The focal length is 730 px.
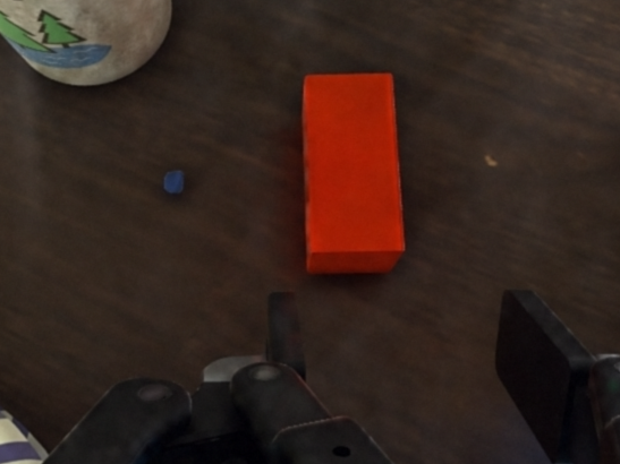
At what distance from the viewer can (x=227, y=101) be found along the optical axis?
0.261 m

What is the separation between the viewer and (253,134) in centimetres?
25.8

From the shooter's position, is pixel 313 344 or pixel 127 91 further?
pixel 127 91

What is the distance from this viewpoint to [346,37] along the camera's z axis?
27.0cm

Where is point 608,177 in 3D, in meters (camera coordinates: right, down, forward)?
(0.102, -0.019, 0.259)

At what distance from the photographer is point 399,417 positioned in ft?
0.765

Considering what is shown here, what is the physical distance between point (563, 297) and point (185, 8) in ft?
0.557

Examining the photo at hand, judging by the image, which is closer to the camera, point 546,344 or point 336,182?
point 546,344

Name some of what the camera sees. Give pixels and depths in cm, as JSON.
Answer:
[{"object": "red block", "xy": [342, 166], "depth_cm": 22.4}]

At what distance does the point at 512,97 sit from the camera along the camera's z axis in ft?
0.872

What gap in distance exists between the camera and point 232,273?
244 mm

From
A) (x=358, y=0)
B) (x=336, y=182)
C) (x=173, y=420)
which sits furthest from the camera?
(x=358, y=0)

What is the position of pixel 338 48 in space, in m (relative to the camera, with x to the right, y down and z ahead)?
(0.010, -0.068, 0.269)

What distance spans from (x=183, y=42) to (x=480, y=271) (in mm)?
135

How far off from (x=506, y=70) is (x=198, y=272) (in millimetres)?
133

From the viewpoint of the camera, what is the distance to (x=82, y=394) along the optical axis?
230mm

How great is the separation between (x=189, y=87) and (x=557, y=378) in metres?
0.172

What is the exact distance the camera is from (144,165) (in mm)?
253
